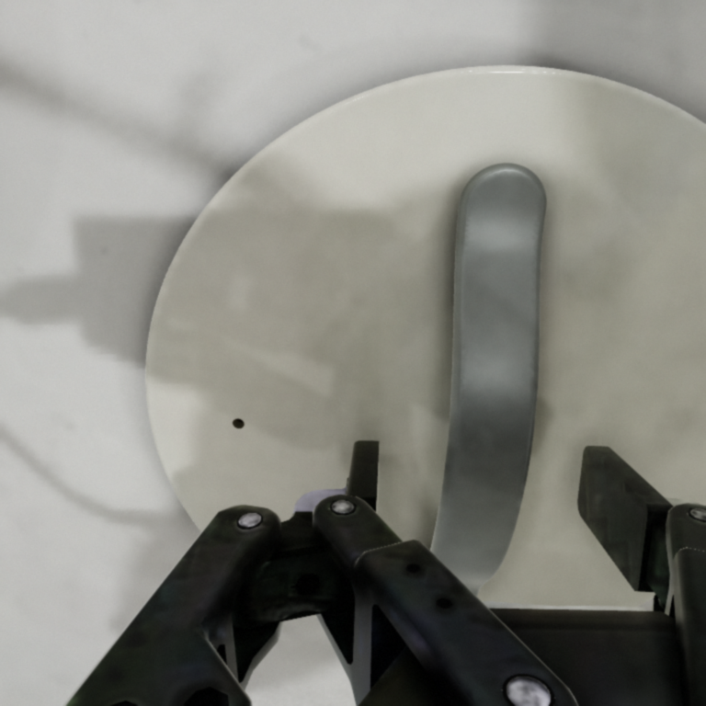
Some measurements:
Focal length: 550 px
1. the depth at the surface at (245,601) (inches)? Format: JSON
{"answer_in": 4.3}
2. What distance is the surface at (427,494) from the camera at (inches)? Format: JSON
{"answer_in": 7.2}
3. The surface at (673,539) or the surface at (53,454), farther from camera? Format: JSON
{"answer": "surface at (53,454)"}
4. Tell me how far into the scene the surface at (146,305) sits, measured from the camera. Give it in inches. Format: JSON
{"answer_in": 6.8}
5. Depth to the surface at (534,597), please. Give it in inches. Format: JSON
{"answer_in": 7.9}
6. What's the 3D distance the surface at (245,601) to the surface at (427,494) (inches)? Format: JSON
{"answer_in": 3.4}
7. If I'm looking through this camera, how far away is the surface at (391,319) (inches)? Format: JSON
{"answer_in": 6.2}
